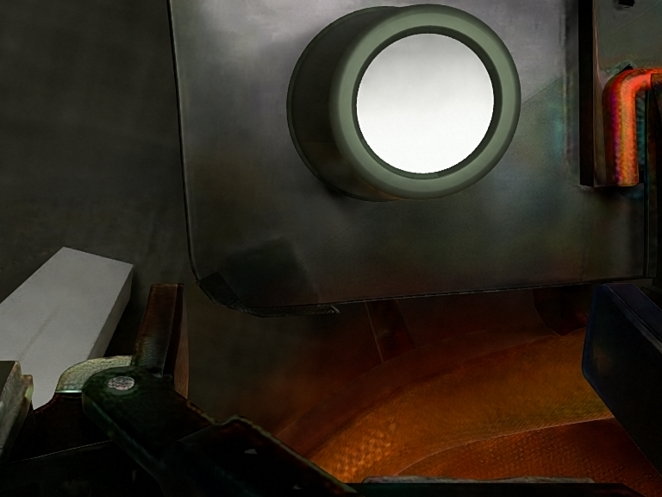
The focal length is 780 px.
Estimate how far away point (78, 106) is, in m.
1.022
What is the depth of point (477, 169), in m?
0.216
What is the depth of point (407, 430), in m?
0.387
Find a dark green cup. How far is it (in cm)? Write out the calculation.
Location: (448, 69)
Edge pixels: (398, 7), (408, 200)
Apparent span = sqrt((408 - 398)**2 + (200 - 7)**2) = 193 px
Actual span ~ 5.2 cm
Depth = focal length * actual span / apparent span = 780 * 5.2 / 193 = 21.0 cm
